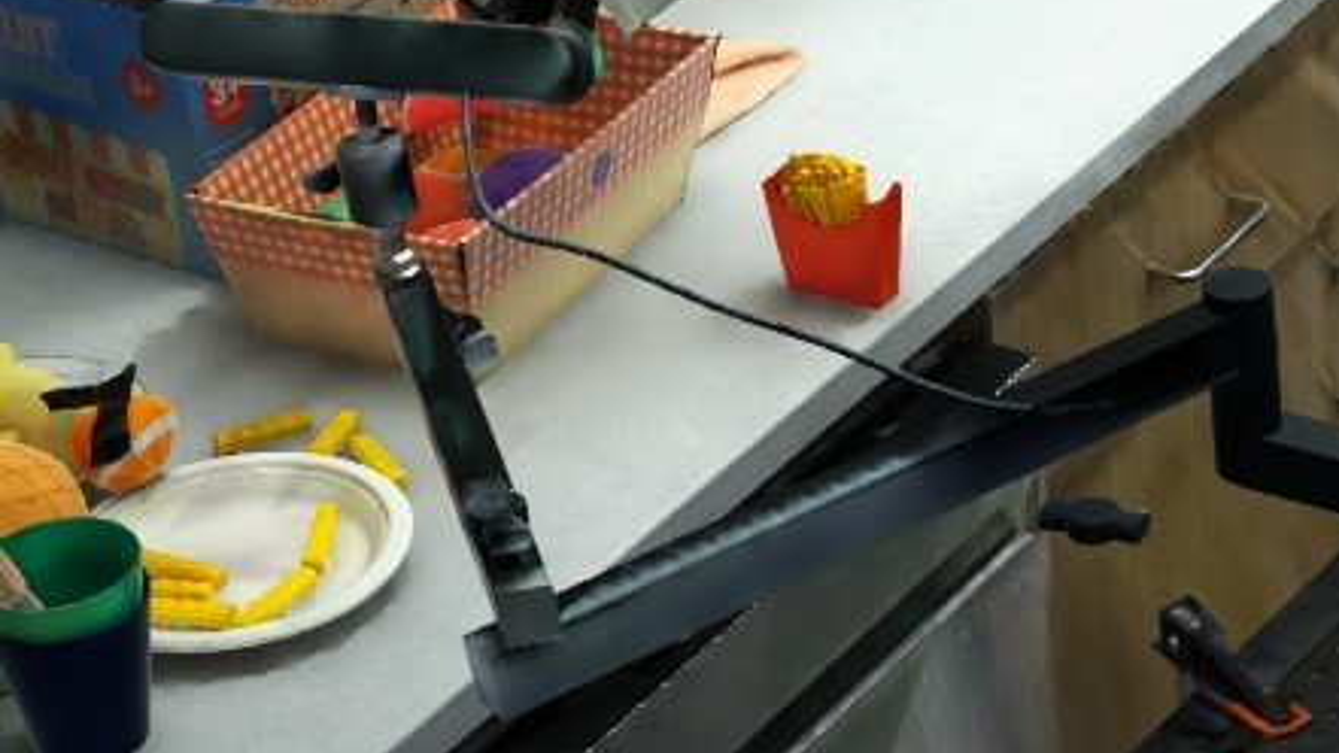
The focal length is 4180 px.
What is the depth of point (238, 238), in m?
2.22
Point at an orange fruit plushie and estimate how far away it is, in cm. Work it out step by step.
Position in the image: (113, 456)
Edge pixels: (89, 370), (148, 479)
Span in pixels = sqrt((148 - 89)^2 + (479 - 370)^2) = 124 px
Actual span ≈ 6.3 cm
Depth = focal length * actual span / span in pixels = 4180 * 6.3 / 124 = 212.4 cm
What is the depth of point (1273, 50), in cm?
258.4
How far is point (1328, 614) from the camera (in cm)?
210.0
